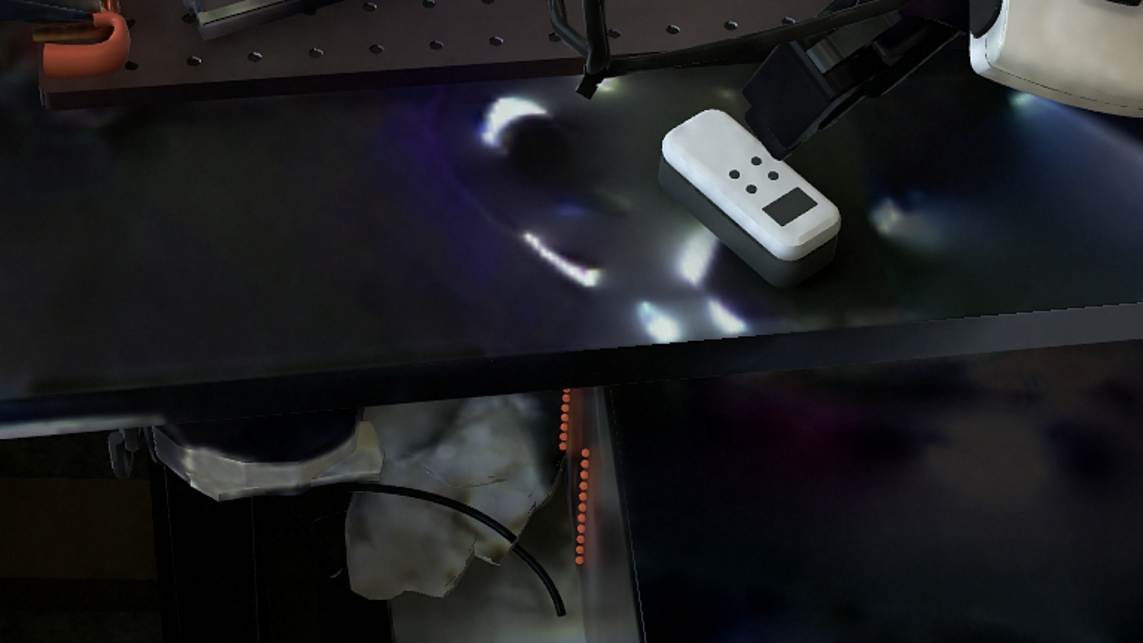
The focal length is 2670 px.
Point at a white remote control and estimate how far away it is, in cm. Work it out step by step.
Position in the image: (776, 206)
Opposite edges: (671, 129), (825, 265)
Size in pixels = √((825 - 671)² + (265 - 129)²) = 205 px
Real size ≈ 8.3 cm
Distance = focal length · real size / size in pixels = 2670 · 8.3 / 205 = 108.1 cm
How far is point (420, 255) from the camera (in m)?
1.06
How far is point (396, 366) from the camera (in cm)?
102.5
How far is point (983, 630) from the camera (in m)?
1.46
